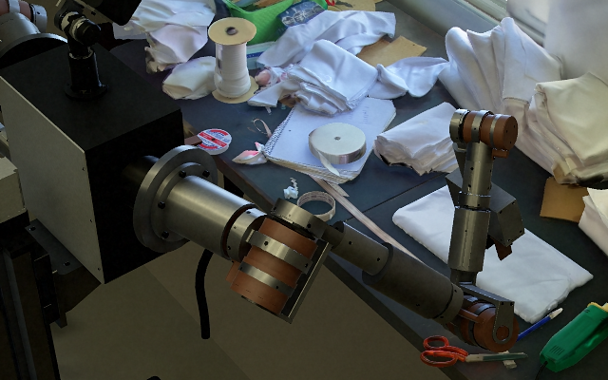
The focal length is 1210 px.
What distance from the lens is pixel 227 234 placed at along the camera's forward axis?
1798 millimetres

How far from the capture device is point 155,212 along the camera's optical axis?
6.033ft

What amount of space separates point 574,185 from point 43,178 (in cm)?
115.1

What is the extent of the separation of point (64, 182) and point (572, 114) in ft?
3.796

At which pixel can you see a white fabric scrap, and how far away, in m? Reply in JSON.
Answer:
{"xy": [279, 82], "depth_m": 2.861}

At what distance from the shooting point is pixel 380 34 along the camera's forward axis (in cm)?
303.9

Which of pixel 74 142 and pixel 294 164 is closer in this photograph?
pixel 74 142

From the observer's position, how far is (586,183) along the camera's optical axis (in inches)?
101.54

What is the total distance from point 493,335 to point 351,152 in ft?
2.755

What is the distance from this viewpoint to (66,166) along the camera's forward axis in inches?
75.35

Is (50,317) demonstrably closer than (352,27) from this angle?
Yes

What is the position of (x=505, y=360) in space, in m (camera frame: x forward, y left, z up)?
(2.207, -0.367, -0.310)

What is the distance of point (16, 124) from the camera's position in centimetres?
202.0

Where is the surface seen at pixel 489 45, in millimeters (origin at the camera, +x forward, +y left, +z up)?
(2740, -419, 327)

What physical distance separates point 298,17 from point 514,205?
3.685ft

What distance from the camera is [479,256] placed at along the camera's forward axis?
196.5 cm

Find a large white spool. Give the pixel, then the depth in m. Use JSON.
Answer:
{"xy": [229, 76], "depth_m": 2.833}

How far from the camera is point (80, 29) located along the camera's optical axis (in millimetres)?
1856

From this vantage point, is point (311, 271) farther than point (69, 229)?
No
